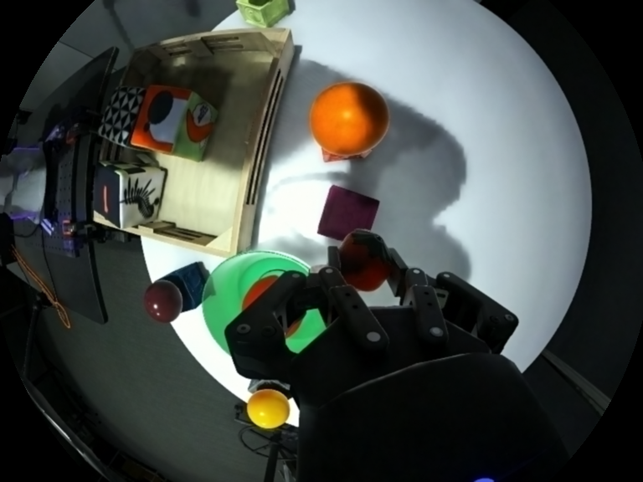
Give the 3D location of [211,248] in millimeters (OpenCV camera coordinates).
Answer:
(-128, 8, 245)

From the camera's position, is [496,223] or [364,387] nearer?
[364,387]

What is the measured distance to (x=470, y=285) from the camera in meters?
0.11

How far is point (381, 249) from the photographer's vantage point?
14.8 centimetres

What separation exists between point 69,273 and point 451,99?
815 millimetres

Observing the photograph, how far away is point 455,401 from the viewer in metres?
0.03

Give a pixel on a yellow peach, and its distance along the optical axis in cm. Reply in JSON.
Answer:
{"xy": [275, 407], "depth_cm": 23.9}

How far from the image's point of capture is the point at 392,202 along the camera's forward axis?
28.8 cm

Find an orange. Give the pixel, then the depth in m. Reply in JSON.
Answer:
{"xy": [352, 113], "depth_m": 0.153}

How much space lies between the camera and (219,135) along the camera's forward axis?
10.53 inches

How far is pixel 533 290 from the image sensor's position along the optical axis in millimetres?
312

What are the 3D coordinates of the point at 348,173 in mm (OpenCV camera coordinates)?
(35, -86, 282)

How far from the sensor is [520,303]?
1.037ft

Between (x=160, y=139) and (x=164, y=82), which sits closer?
(x=160, y=139)

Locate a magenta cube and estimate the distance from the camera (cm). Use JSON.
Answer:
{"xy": [339, 217], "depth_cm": 24.0}

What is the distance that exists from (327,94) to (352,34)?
21.5cm

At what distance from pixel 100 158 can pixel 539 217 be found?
30.14 inches

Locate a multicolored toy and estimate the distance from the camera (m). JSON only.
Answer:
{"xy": [169, 116], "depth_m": 0.188}

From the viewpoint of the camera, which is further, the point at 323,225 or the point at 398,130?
the point at 398,130

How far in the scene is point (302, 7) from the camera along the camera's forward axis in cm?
23.1

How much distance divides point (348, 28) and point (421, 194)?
0.28m
